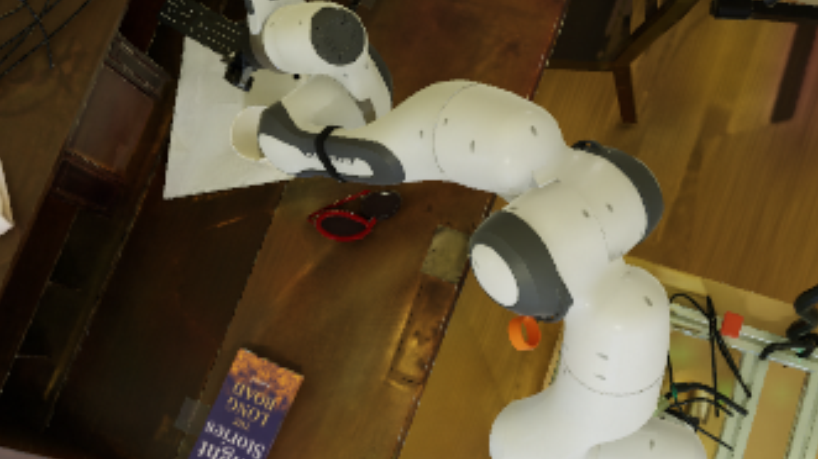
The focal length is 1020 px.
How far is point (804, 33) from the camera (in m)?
2.444
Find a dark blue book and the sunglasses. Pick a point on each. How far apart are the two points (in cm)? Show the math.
Dark blue book: at (243, 452), depth ≈ 155.9 cm
Sunglasses: at (386, 203), depth ≈ 162.9 cm
Offset across the image ≈ 43.9 cm
Depth offset = 162.9 − 155.9 = 7.0 cm
Straight-line distance = √(offset across the image² + depth offset²) = √(43.9² + 7.0²) = 44.5 cm
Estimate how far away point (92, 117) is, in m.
1.508
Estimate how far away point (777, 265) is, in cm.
236.1
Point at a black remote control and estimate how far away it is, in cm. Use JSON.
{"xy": [193, 23], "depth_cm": 151.0}
